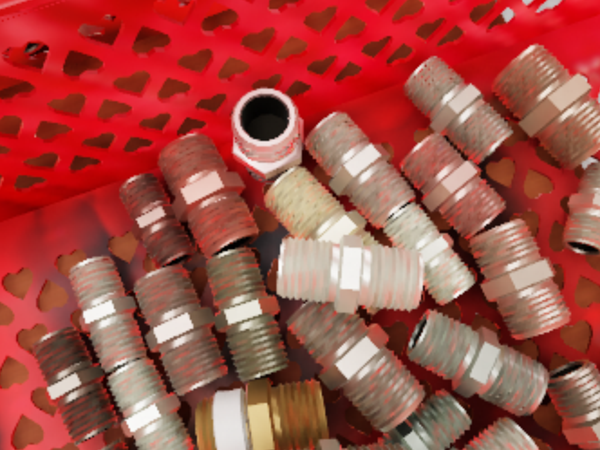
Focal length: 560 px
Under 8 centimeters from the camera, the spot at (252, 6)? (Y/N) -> N
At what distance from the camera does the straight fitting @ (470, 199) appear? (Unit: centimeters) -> 18.7 centimeters
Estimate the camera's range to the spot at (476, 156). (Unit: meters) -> 0.198 meters
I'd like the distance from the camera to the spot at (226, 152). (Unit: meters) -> 0.212 meters
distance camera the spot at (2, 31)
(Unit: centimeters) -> 13.1 centimeters
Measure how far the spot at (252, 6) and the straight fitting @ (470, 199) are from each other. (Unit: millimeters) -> 93 millimeters
